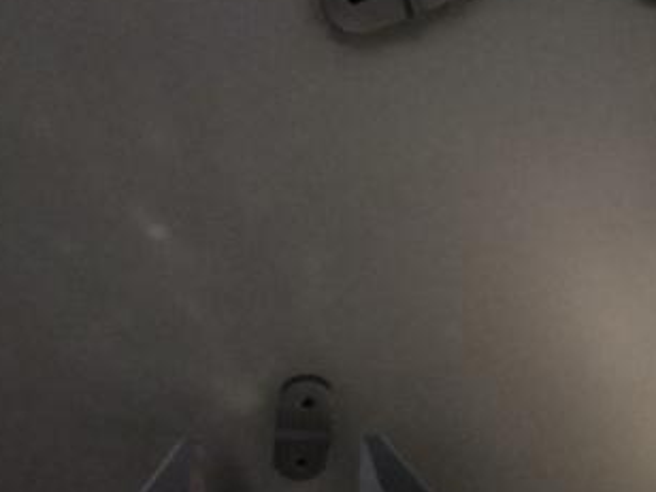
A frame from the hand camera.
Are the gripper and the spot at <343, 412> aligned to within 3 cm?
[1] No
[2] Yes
[2]
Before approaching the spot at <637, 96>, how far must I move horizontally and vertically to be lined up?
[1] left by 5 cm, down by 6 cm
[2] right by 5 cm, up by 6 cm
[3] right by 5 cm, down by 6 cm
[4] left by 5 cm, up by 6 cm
[2]
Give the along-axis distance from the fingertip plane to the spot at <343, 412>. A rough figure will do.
1 cm
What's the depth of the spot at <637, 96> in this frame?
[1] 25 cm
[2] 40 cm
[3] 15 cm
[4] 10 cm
[4]
